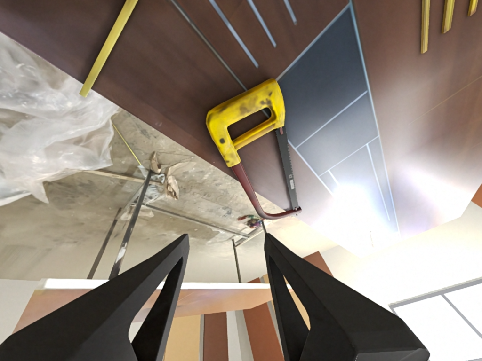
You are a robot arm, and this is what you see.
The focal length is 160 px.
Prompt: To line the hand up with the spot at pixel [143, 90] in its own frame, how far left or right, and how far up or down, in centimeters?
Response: 12.3 centimeters to the left; 12.2 centimeters up

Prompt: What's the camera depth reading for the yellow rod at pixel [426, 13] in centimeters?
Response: 23.1 centimeters

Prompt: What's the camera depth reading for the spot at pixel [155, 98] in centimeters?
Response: 23.8 centimeters

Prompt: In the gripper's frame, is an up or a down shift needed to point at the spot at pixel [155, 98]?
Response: up

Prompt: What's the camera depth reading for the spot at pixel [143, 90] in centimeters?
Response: 22.7 centimeters

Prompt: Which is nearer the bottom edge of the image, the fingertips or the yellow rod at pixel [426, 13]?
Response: the fingertips

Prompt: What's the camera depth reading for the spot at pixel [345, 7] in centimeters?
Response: 21.1 centimeters

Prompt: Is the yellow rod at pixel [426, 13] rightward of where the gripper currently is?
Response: yes

